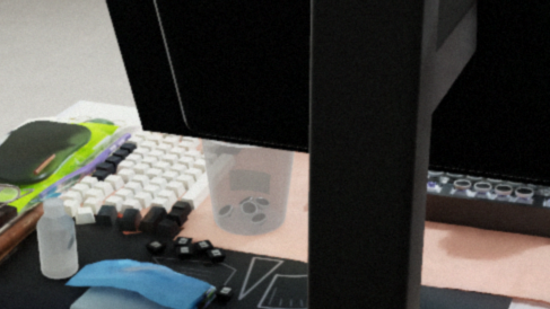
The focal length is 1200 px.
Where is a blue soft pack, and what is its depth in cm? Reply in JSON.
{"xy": [122, 272], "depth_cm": 102.1}
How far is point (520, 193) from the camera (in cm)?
110.6
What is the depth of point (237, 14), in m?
0.868
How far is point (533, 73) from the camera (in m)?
0.804
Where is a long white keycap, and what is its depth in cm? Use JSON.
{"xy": [202, 185], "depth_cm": 119.8}
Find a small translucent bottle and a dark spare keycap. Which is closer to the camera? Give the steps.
Small translucent bottle: pixel (57, 232), depth ≈ 103.6 cm
Dark spare keycap: pixel (155, 214), depth ≈ 114.2 cm
Compare the depths: 103.6 < 114.2
Closer to the camera: small translucent bottle
